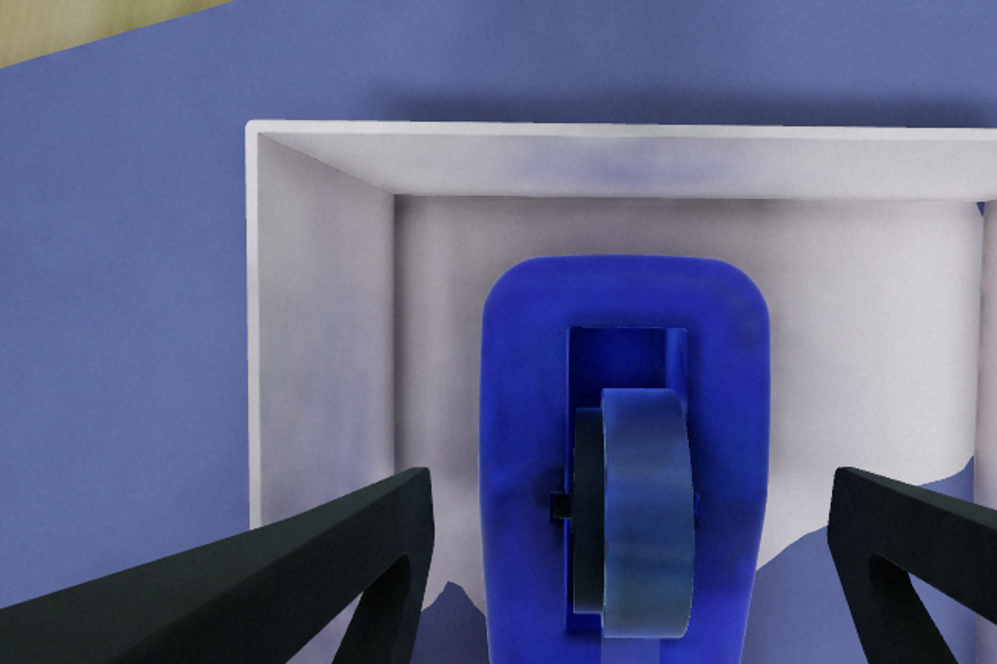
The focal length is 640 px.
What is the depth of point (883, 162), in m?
0.108
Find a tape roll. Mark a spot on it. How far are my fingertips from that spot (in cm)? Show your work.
Where the fingertips would meet: at (631, 502), depth: about 10.5 cm
Tape roll: at (626, 583), depth: about 9.3 cm
Ahead = object depth - fingertip depth = 9.3 - 10.5 = -1.2 cm
Right of the fingertips: about -0.2 cm
Down from the fingertips: about 0.8 cm
Distance = sqrt(ahead^2 + right^2 + down^2) = sqrt((-1.2)^2 + (-0.2)^2 + 0.8^2) = 1.5 cm
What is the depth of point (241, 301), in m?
0.160
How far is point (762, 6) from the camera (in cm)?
15.7
